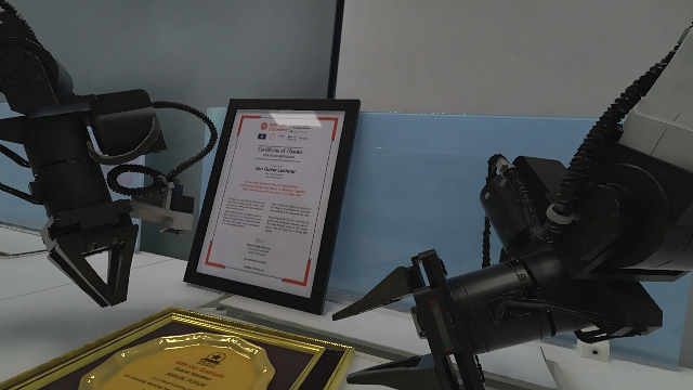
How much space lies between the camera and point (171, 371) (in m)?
0.311

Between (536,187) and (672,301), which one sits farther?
(672,301)

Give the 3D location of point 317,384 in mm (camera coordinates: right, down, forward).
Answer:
(-26, 174, 313)

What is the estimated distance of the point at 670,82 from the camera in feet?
0.556

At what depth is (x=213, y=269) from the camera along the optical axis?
55.3cm

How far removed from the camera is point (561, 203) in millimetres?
186

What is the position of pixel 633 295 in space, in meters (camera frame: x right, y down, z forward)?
(0.173, 0.060, 0.204)

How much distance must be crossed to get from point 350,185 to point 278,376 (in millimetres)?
309

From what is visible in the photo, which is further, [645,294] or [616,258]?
[645,294]

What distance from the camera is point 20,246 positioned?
69.4 centimetres

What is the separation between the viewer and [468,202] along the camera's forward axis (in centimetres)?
49.4

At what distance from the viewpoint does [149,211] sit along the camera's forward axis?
0.394 m

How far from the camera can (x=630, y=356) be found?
0.431 m

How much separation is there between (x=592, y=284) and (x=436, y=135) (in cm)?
32.9

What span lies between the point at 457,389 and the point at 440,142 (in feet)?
1.145

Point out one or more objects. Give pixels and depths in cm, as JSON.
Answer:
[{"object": "black framed certificate", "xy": [278, 159], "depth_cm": 56.3}]

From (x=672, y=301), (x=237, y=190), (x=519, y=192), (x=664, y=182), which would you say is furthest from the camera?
(x=237, y=190)

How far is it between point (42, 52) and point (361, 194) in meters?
0.410
